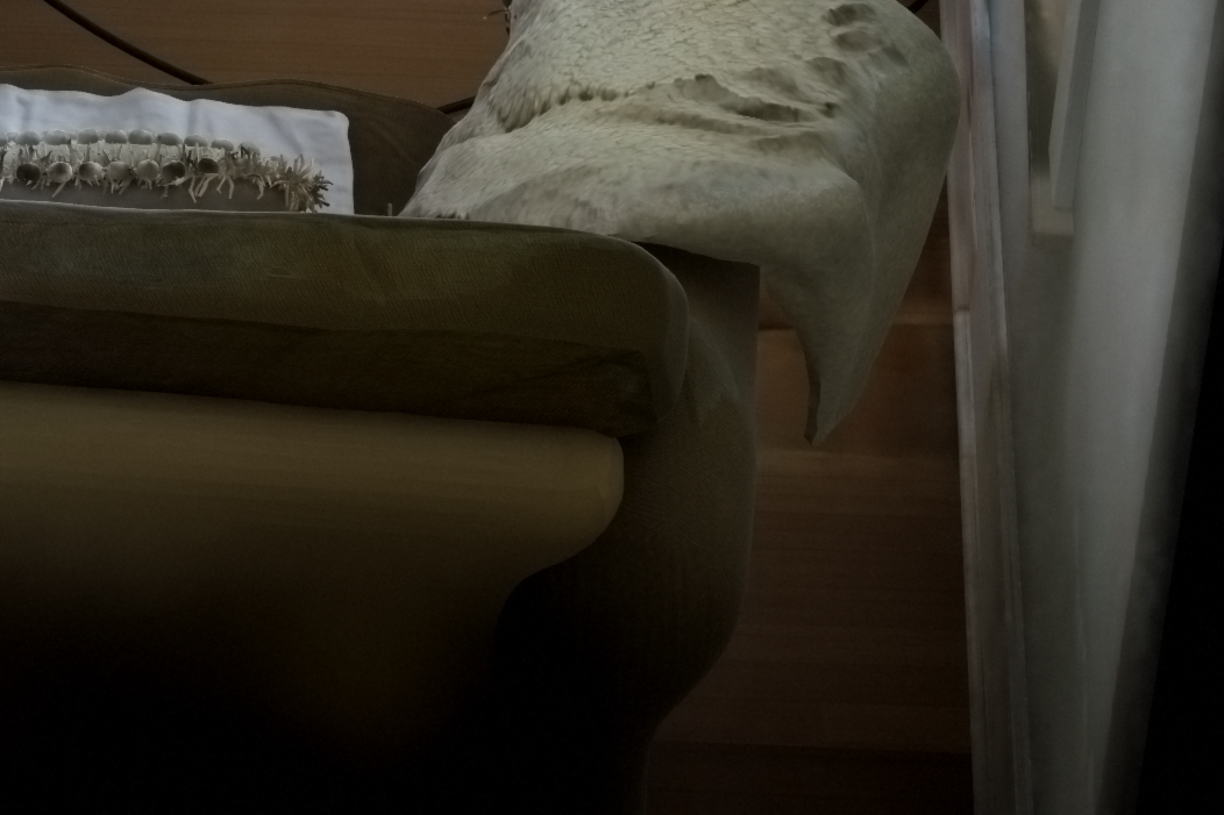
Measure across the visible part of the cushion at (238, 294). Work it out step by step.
Physical span ~ 14.6 cm
Endpoints: (229, 398), (246, 211)
Span in pixels = sqrt((246 - 229)**2 + (398 - 211)**2) = 188 px
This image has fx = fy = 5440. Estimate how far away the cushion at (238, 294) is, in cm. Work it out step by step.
Distance = focal length * physical span / span in pixels = 5440 * 14.6 / 188 = 422.5 cm
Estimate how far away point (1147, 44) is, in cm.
425.2
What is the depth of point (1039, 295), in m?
5.029
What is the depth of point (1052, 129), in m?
4.813
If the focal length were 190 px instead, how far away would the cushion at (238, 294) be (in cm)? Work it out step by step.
Distance = focal length * physical span / span in pixels = 190 * 14.6 / 188 = 14.8 cm
